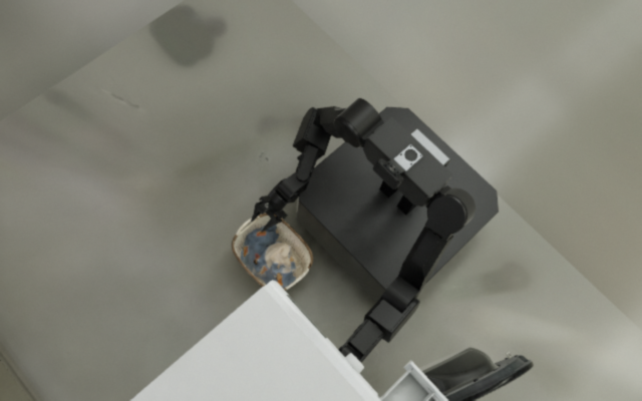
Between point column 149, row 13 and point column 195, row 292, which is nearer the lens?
point column 195, row 292

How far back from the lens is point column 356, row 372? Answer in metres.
1.59 metres

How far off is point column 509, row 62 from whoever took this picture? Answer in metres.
2.97 metres

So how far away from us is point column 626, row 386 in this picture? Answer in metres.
2.47 metres

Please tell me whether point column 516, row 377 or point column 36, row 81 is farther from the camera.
point column 36, row 81

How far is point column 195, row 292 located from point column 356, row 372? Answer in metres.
1.05 metres

